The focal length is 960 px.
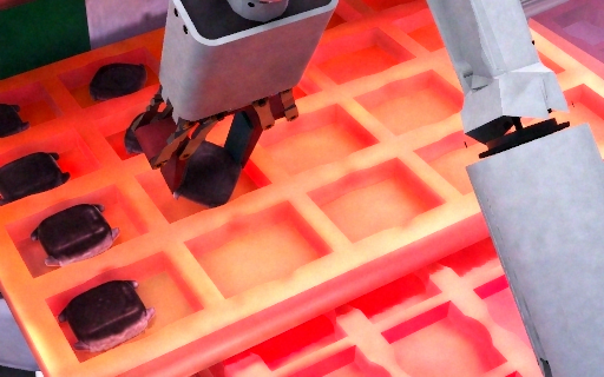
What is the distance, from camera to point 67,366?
0.559m

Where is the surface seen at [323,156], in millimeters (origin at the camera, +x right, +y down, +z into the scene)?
(17, -25, 735)

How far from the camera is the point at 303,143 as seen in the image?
0.747m

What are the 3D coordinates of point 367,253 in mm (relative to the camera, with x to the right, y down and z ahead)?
(43, 43, 628)

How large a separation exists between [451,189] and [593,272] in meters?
0.310

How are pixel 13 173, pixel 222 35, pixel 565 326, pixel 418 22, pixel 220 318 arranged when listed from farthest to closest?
pixel 418 22 > pixel 13 173 > pixel 220 318 > pixel 222 35 > pixel 565 326

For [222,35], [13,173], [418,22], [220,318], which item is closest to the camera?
[222,35]

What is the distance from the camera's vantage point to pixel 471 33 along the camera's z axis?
1.315ft

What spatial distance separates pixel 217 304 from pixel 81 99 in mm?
280

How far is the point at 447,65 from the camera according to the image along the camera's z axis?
0.803 m

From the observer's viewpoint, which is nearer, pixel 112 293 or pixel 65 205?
pixel 112 293

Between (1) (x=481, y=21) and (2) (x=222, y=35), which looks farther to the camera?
(2) (x=222, y=35)

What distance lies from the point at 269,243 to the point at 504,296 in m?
0.172

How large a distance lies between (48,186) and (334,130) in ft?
0.730

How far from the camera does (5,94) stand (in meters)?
0.778

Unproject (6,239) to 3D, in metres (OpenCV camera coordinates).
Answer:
(-0.196, 0.034, 0.641)

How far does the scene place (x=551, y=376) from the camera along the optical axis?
15.44 inches

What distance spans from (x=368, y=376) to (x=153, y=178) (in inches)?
8.34

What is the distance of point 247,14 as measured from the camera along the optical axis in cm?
49.5

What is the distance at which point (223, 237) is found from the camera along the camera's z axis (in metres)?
0.656

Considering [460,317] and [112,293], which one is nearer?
[112,293]

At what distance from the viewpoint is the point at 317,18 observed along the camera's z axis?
51.4 cm

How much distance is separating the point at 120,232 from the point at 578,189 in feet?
1.244
